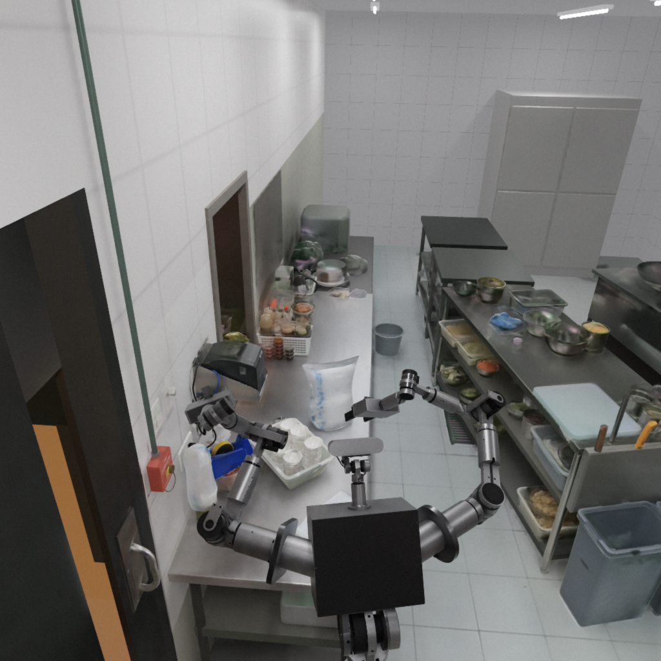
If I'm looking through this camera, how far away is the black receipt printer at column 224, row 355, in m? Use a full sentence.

The black receipt printer at column 224, row 355 sits 1.88 m from the camera.

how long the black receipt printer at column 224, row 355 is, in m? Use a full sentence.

Measured end to end, the black receipt printer at column 224, row 355 is approximately 0.22 m.

